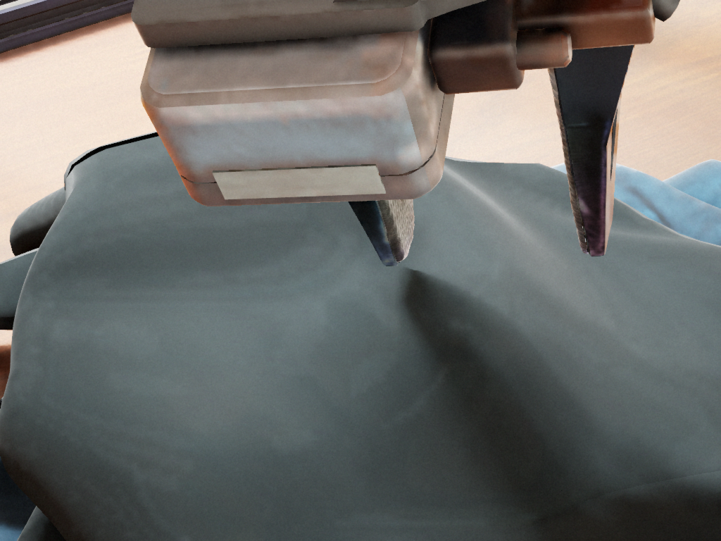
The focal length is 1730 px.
how far is it pixel (264,39) to pixel (315,475)
I need it in millimetres.
104

Who's closer to the camera, pixel (80,427) or pixel (443,127)?
pixel (443,127)

Compare the depth of pixel (667,165) and pixel (87,196); which is closer to the camera?
pixel (87,196)

From where the camera stands, is pixel (315,475) or pixel (167,44) closer?
pixel (167,44)

